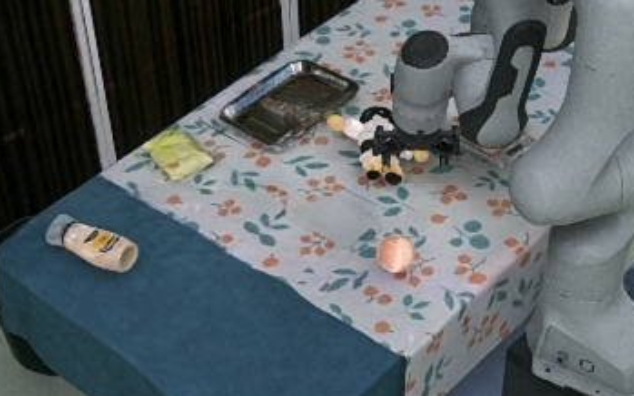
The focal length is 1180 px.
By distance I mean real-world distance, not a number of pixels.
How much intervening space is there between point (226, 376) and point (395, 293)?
31.6 centimetres

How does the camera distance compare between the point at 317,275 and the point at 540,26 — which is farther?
the point at 317,275

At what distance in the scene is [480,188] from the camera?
2.125m

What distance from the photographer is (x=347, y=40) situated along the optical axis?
249.3 cm

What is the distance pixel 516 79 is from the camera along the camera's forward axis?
1676 mm

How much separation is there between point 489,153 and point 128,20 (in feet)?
2.982

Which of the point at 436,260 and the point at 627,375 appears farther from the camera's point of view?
the point at 436,260

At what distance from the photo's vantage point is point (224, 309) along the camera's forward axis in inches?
75.47

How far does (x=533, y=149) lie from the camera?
1571 mm

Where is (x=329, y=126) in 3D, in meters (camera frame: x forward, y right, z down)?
(2.184, 0.023, -0.132)

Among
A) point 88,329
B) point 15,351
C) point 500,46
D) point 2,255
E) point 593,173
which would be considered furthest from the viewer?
point 15,351

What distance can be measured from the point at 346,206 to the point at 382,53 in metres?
0.481

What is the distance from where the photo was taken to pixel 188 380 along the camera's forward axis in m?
1.807

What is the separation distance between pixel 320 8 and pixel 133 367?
132.5cm

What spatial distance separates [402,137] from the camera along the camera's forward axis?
1924mm

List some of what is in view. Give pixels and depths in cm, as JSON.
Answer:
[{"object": "yellow-green packet", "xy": [182, 149], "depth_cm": 221.1}, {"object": "mayonnaise bottle", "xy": [75, 240], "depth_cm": 199.3}, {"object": "silver metal tray", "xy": [304, 108], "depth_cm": 231.8}]

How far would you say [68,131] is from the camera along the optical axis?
8.755ft

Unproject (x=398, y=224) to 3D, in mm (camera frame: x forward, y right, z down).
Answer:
(2059, 141, 46)
